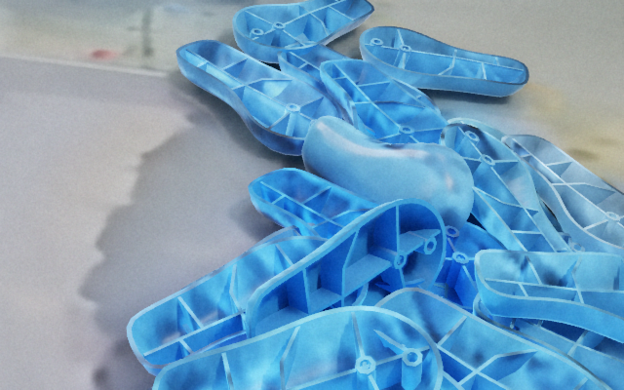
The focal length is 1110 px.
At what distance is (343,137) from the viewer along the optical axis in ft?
1.272

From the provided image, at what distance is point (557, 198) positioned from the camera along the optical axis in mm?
395

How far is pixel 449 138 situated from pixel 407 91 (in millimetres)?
57

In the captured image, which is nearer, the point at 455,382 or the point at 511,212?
the point at 455,382

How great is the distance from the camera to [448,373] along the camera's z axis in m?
0.296

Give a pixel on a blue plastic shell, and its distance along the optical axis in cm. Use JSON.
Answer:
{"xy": [404, 54], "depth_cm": 46.4}

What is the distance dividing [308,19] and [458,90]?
0.072 m

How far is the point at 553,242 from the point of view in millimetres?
369

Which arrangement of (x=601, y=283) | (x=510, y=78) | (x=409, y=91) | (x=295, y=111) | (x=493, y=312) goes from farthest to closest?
(x=510, y=78) > (x=409, y=91) > (x=295, y=111) > (x=601, y=283) > (x=493, y=312)

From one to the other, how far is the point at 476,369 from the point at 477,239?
71 millimetres

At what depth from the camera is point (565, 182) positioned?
0.407m

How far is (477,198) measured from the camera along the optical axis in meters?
0.365

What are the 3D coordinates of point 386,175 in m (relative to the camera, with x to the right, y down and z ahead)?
(0.025, -0.007, 0.371)

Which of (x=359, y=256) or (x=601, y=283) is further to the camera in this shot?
(x=601, y=283)

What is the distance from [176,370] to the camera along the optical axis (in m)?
0.281

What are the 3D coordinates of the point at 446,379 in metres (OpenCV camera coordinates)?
(0.035, 0.048, 0.288)

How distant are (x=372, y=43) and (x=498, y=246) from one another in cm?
13.6

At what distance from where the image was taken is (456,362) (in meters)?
0.293
